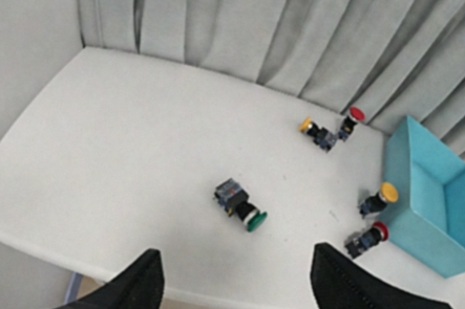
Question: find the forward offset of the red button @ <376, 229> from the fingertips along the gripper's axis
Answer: Approx. 25.3 centimeters

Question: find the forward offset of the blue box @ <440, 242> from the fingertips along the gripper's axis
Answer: Approx. 21.8 centimeters

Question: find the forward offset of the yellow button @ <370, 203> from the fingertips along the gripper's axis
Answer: Approx. 29.7 centimeters

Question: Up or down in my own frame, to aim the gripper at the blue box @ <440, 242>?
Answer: Down

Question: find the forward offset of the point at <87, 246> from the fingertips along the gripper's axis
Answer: Approx. 16.4 centimeters

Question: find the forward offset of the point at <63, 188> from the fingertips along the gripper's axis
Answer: Approx. 22.0 centimeters

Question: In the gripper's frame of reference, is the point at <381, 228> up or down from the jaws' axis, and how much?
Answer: 13.2 centimeters down

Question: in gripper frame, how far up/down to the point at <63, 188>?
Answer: 4.0 centimeters down

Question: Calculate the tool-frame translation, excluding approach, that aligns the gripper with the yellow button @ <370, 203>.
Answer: 23.3 centimeters right, then 10.3 centimeters down

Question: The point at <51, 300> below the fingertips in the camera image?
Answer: Yes

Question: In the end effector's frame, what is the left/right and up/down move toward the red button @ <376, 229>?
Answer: 22.9 centimeters right, then 13.1 centimeters down

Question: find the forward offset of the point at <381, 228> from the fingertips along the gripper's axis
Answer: Approx. 25.7 centimeters

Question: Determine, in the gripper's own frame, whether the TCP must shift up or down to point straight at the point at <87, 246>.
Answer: Down

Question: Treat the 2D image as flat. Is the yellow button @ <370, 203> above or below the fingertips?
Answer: Above

